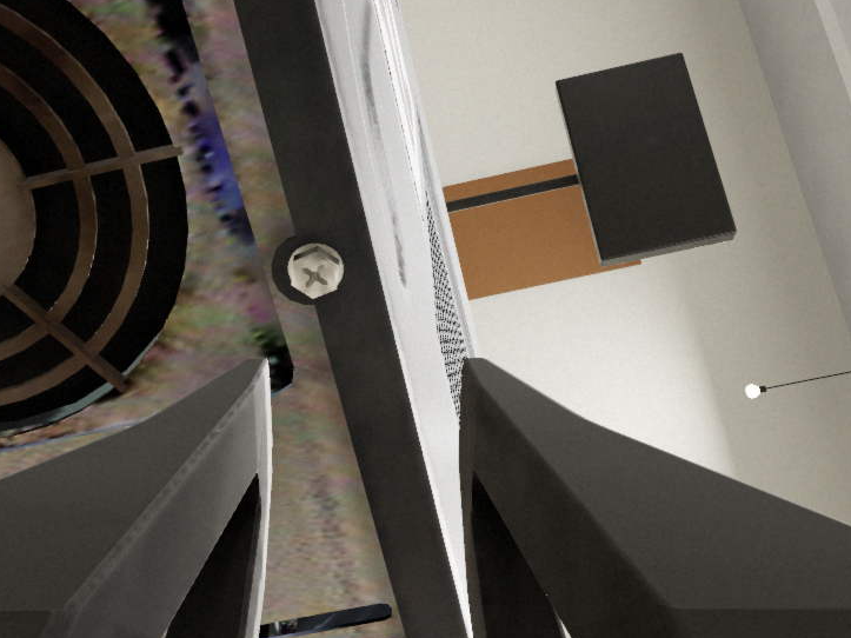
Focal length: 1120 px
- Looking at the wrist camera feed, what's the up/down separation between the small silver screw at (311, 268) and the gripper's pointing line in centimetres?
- up 0.5 cm
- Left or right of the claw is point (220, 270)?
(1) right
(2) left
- (2) left
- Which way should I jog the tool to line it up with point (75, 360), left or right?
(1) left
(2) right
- (1) left
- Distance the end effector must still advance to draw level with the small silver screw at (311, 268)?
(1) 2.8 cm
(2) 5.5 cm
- (1) 2.8 cm
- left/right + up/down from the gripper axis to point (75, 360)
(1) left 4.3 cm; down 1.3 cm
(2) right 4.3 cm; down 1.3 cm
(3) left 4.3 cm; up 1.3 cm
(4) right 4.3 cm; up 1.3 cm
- (1) left 4.3 cm; down 1.3 cm
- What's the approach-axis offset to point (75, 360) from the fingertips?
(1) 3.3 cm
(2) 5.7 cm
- (1) 3.3 cm
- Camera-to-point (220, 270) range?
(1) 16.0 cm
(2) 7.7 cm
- (1) 16.0 cm
